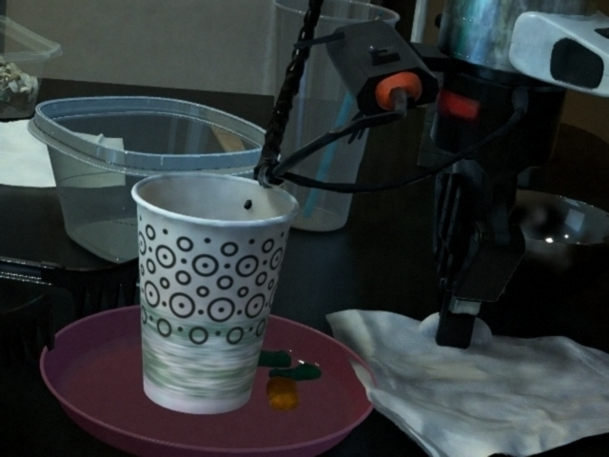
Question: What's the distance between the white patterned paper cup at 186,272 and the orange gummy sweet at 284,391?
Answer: Between the white patterned paper cup at 186,272 and the orange gummy sweet at 284,391, the distance is 105 mm.

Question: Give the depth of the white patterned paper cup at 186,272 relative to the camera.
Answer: From the viewpoint of this photo, the white patterned paper cup at 186,272 is 673 mm away.

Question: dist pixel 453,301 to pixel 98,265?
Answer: The direct distance between pixel 453,301 and pixel 98,265 works out to 257 mm.

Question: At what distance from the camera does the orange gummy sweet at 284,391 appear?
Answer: The range from the camera to the orange gummy sweet at 284,391 is 735 mm.

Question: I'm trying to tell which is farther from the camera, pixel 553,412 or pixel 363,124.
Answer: Between pixel 553,412 and pixel 363,124, the more distant from the lens is pixel 553,412.

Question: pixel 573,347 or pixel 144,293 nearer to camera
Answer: Comparing pixel 573,347 and pixel 144,293, the smaller distance from the camera belongs to pixel 144,293.

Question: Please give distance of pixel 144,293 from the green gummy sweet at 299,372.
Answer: The distance of pixel 144,293 from the green gummy sweet at 299,372 is about 117 mm.

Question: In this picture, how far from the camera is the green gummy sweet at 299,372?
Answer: Looking through the camera, the green gummy sweet at 299,372 is about 765 mm away.

